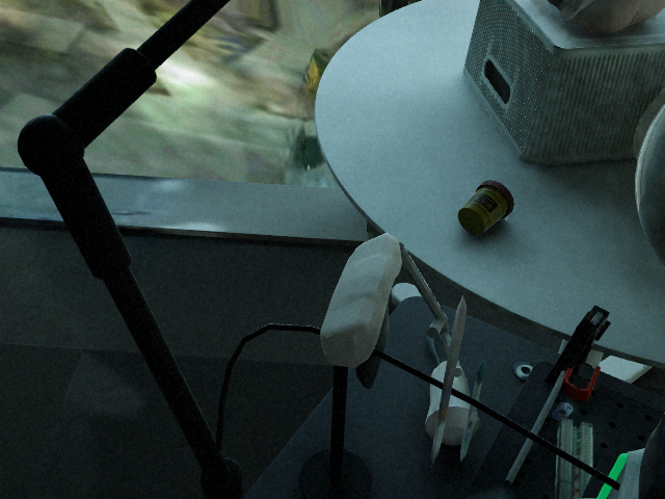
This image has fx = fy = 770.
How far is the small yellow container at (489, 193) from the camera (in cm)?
88.9
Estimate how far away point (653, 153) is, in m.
0.322
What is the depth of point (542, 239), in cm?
90.1
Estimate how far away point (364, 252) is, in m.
0.528
